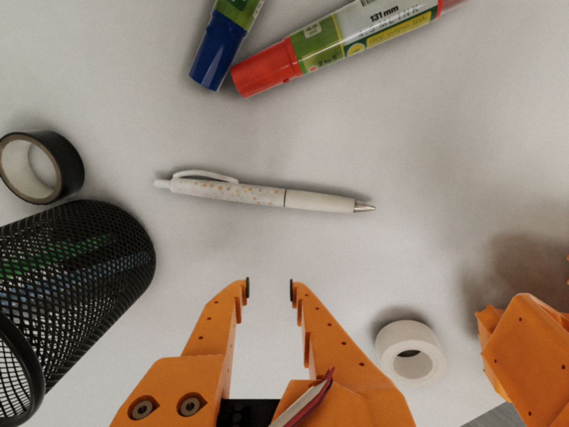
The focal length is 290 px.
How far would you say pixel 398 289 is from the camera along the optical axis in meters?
0.20

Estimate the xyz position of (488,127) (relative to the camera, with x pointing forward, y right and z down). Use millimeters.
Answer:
(158, 110, -46)

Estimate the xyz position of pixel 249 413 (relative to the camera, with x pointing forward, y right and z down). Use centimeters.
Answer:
(7.0, -0.8, 4.8)

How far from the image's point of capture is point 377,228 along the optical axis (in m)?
0.19

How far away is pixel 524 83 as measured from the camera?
0.15 m

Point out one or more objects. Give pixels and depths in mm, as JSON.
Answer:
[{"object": "black mesh pen holder", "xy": [120, 223], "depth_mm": 193}]

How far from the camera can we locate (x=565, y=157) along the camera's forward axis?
158 mm

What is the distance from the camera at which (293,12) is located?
15.2 centimetres

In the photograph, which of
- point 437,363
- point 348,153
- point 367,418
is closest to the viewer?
point 367,418

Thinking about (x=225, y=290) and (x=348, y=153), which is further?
(x=348, y=153)

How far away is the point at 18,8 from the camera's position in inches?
6.69

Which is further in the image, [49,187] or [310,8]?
[49,187]

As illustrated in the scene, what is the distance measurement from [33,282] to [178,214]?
0.09 metres

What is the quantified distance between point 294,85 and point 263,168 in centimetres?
5.1

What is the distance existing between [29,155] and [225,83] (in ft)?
0.50

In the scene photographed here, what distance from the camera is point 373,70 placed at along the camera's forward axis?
156mm

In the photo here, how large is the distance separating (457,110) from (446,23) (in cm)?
4.3

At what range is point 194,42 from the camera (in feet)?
0.54
